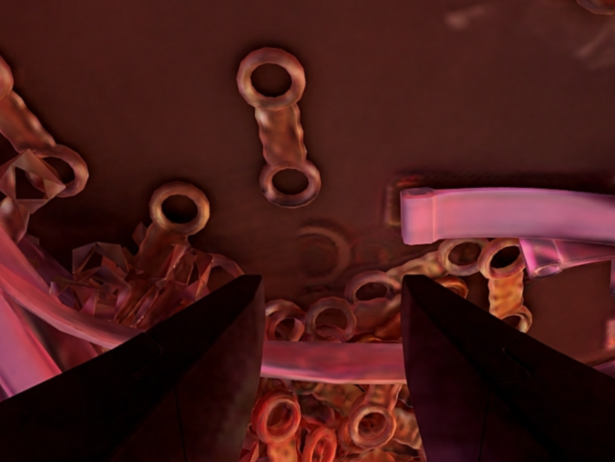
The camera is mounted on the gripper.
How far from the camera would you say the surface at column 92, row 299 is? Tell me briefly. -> Estimated at 25.3 centimeters.
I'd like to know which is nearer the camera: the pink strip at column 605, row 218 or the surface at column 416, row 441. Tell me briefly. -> Going with the pink strip at column 605, row 218.
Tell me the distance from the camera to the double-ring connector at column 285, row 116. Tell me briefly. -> About 22.7 centimeters.
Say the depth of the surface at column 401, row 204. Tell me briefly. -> 24.2 centimeters, roughly.
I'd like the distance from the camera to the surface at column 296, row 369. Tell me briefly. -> Around 25.3 centimeters.
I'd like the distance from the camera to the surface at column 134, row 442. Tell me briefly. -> 7.0 centimeters.
